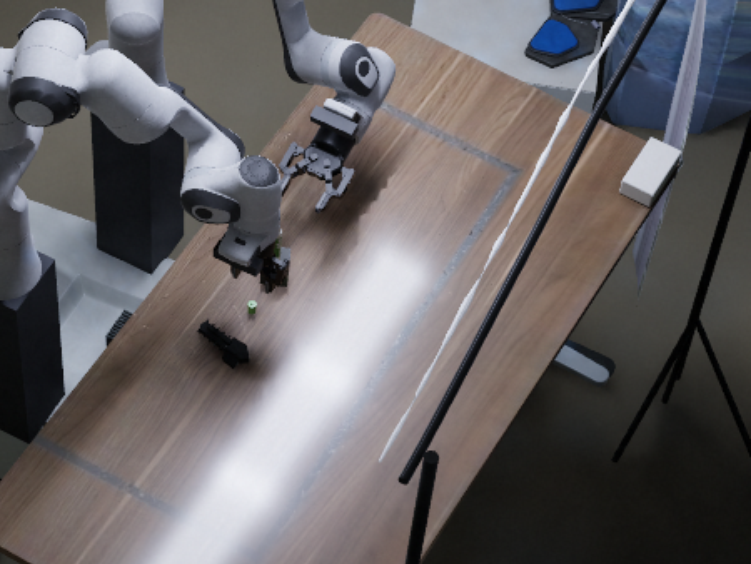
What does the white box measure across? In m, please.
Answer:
about 0.08 metres
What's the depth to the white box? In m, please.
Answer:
about 4.66 metres
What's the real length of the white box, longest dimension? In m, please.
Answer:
about 0.14 metres
